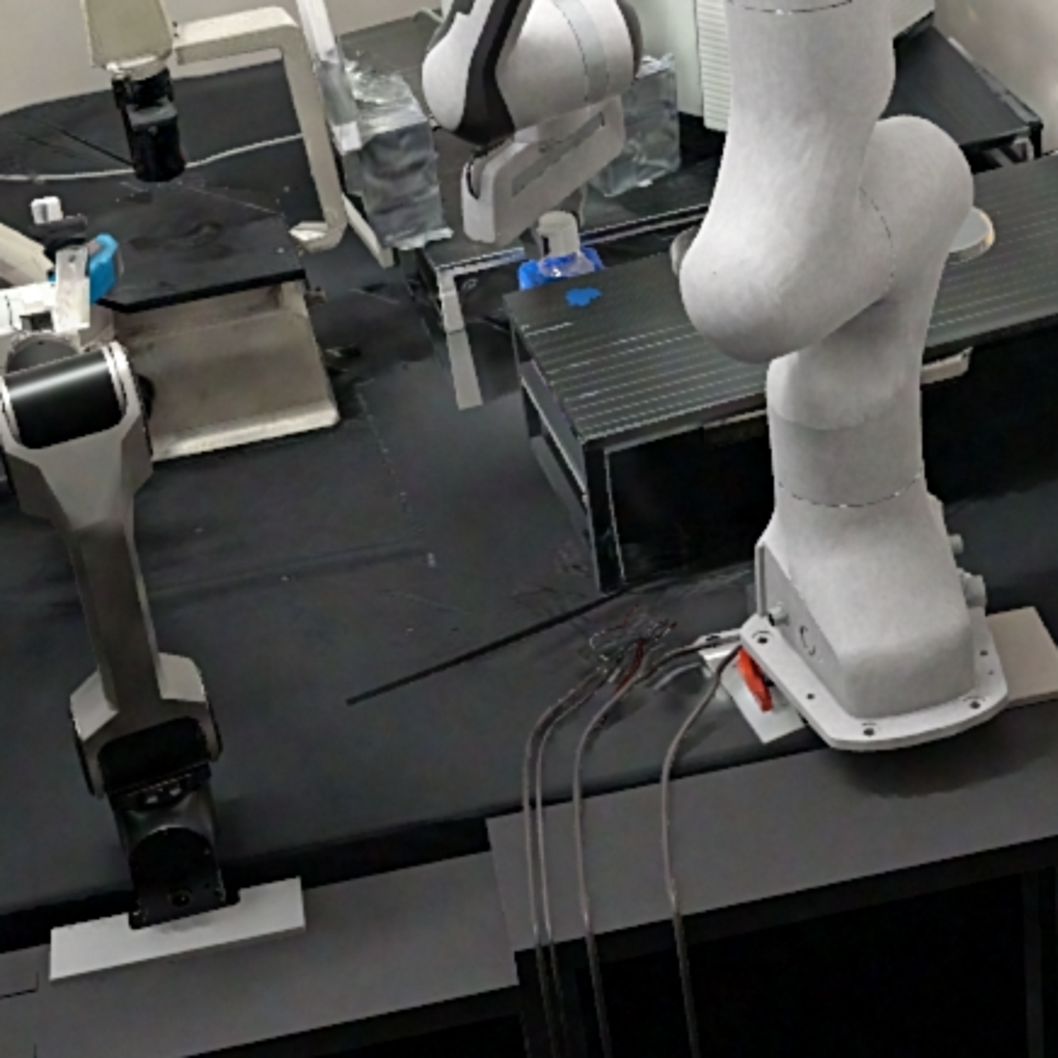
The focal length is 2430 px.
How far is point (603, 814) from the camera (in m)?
1.756
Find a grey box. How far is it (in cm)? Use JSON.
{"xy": [399, 190], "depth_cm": 218.4}
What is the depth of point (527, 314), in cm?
207.5
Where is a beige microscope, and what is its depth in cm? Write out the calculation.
Pixel: (214, 360)
Endpoints: (213, 17), (213, 448)
Size in the image = 448 − 17 = 431 px
Physical size ≈ 40.2 cm
Depth = focal length × physical size / size in the image = 2430 × 40.2 / 431 = 226.6 cm
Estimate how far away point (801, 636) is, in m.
1.791
